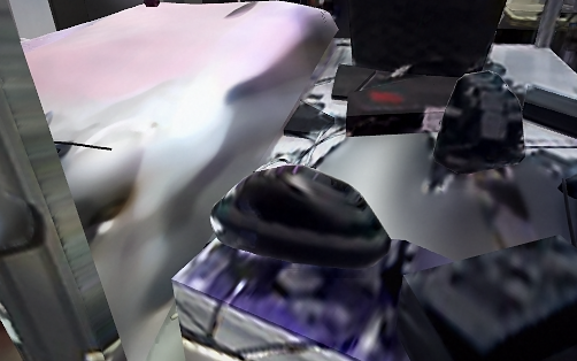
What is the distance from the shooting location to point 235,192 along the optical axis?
33.0cm

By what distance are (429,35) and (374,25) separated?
0.438 ft

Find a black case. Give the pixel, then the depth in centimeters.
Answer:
(333, 222), 30.2 centimeters

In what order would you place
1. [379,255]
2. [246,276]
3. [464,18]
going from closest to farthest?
[379,255] < [246,276] < [464,18]

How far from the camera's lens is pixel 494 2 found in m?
1.007

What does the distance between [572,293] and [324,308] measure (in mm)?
155

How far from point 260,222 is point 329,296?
7.4 centimetres

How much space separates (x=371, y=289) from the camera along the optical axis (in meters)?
0.336

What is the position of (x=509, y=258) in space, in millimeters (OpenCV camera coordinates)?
(145, 51, 295)

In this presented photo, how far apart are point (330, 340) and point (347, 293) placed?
0.154 ft

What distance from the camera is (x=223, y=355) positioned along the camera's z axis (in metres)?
0.356

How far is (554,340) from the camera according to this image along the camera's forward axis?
232 mm

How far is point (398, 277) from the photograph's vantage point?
0.347m

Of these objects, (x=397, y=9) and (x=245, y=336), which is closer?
(x=245, y=336)

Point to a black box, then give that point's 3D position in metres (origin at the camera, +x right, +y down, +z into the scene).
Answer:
(515,315), at (0.126, 0.075, 0.248)

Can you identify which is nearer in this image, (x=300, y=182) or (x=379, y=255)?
(x=300, y=182)

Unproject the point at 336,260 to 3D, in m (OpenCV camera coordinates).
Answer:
(0.034, 0.057, 0.325)

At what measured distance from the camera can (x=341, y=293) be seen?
33.1 cm

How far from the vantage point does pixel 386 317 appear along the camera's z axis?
1.017 feet
